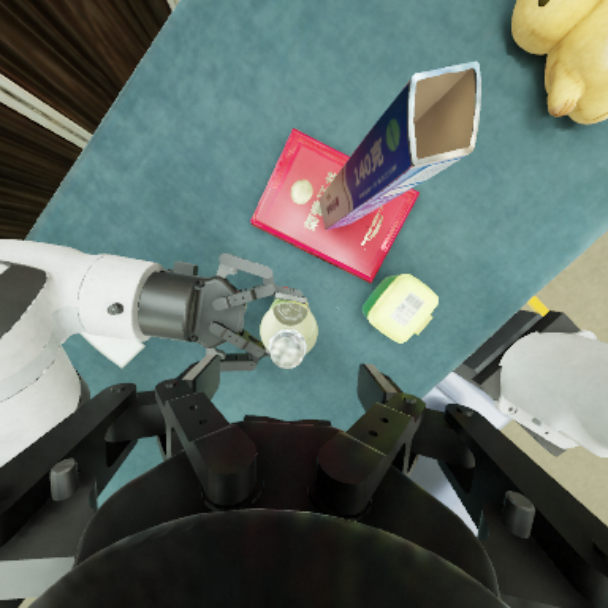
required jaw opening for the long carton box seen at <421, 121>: 5.9 centimetres
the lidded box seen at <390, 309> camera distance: 33.3 centimetres
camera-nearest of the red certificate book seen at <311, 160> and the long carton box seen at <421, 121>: The long carton box
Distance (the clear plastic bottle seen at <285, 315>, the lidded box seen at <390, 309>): 18.4 centimetres
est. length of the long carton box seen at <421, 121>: 15.5 centimetres
